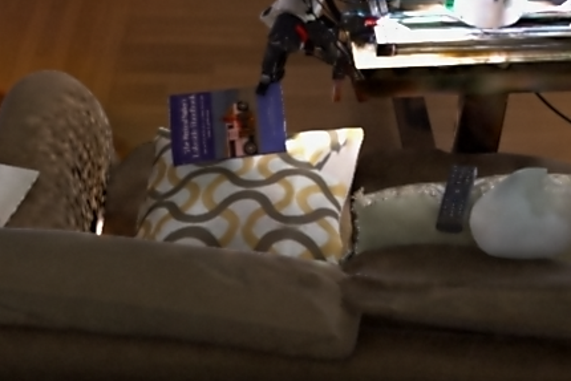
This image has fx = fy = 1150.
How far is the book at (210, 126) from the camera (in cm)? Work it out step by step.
Real size ≈ 23.2 cm
Endpoints: (170, 131), (284, 118)
Apparent size = √((284 - 170)² + (131 - 118)²) = 115 px
Depth = focal length × real size / apparent size = 1150 × 23.2 / 115 = 232.0 cm
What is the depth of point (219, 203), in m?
2.291
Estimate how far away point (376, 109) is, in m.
3.593
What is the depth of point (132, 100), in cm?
368.4
